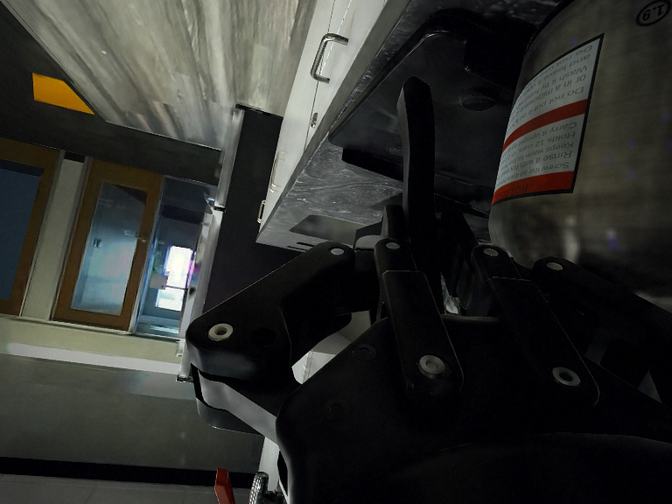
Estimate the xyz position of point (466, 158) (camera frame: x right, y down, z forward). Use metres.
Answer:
(0.125, -0.089, 0.371)

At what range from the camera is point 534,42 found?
17.0 cm

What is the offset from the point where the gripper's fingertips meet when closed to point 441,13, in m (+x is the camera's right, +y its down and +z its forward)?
(0.020, -0.117, 0.036)

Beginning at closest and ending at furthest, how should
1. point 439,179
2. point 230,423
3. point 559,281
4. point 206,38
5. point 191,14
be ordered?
point 230,423, point 559,281, point 439,179, point 191,14, point 206,38

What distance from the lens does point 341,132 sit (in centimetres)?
36.5

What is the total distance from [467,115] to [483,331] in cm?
23.6

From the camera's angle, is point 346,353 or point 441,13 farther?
point 441,13

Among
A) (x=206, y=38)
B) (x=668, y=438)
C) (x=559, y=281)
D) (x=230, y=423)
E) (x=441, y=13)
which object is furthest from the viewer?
(x=206, y=38)

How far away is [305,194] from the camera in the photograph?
0.731 metres

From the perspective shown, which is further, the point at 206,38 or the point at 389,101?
the point at 206,38

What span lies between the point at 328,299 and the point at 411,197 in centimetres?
6.0

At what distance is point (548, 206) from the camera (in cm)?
13.5

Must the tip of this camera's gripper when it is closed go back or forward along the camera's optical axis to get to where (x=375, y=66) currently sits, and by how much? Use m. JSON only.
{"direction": "forward", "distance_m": 0.098}

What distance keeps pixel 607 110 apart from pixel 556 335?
83 millimetres

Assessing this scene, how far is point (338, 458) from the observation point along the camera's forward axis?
0.212 ft

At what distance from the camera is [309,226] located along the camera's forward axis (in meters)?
1.449

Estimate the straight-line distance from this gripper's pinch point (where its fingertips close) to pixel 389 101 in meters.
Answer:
0.155

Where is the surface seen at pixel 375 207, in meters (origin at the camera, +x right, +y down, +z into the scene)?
(0.075, -0.083, 0.729)

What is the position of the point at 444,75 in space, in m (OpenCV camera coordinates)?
(0.068, -0.110, 0.243)

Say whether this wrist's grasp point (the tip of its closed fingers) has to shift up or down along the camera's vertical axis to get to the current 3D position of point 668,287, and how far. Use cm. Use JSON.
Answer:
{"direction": "down", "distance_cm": 2.1}

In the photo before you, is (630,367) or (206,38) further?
(206,38)

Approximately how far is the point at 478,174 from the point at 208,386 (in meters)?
0.384

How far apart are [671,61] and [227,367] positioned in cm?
14.6

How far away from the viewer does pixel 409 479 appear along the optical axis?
43 mm

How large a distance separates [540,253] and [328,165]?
1.326ft

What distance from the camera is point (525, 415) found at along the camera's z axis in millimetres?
74

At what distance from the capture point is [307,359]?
1.644m
